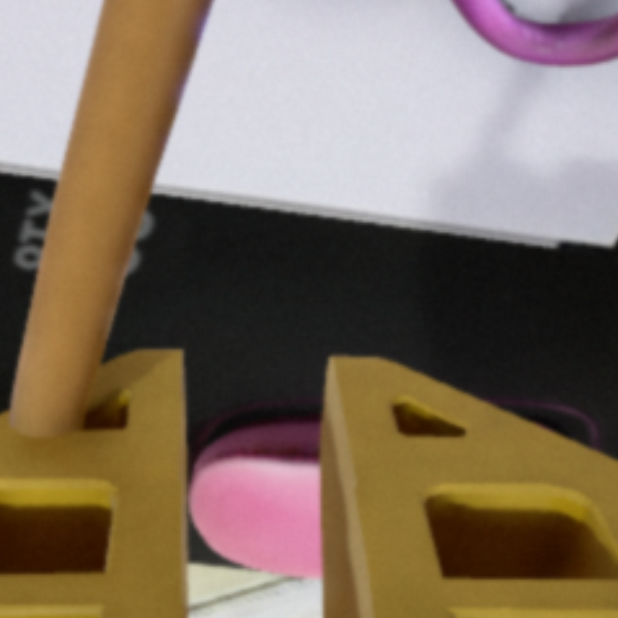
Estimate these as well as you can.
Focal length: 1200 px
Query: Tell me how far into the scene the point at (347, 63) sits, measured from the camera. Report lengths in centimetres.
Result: Estimated at 24.0 cm.
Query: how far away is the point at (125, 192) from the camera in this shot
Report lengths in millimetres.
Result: About 64 mm from the camera.
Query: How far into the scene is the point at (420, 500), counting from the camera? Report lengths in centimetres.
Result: The point at (420, 500) sits about 7.6 cm away.
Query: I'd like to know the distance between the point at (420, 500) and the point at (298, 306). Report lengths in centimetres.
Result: Estimated: 22.5 cm.
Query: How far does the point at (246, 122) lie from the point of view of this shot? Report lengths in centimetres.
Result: Its depth is about 25.1 cm.
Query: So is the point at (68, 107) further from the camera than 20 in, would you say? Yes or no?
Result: No
